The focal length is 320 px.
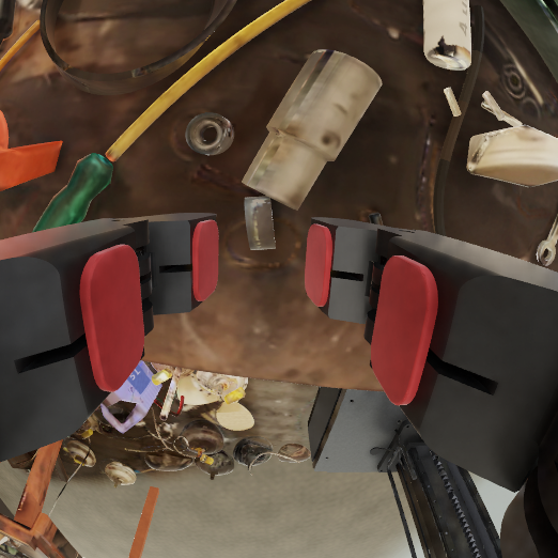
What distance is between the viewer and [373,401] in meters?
0.650

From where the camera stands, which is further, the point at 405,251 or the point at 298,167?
the point at 298,167

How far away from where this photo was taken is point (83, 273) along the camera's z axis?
5.8 cm

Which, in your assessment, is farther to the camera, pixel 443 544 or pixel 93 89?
pixel 443 544

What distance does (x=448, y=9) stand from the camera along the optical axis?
0.118m

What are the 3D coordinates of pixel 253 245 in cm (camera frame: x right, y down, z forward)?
(-1.3, -1.7, 16.6)

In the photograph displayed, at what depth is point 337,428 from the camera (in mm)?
674

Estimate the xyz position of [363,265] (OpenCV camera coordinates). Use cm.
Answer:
(3.3, -0.5, 12.2)

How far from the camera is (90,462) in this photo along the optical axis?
120.8 cm

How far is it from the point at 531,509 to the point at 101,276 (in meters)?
0.094

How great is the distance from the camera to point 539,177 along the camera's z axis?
0.147m

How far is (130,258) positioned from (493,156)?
7.24 inches

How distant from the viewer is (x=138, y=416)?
91.8cm

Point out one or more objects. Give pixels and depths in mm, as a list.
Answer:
- white capacitor (444, 20): 122 mm
- green-handled yellow screwdriver (99, 168): 151 mm
- small translucent tube (263, 228): 159 mm
- cream-white block (502, 152): 142 mm
- beige stepped cylinder (334, 92): 130 mm

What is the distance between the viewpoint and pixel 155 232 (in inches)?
4.56

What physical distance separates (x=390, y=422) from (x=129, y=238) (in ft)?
2.476

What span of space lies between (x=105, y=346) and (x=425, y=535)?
30.45 inches

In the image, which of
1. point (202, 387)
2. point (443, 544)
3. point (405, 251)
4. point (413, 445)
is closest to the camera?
point (405, 251)
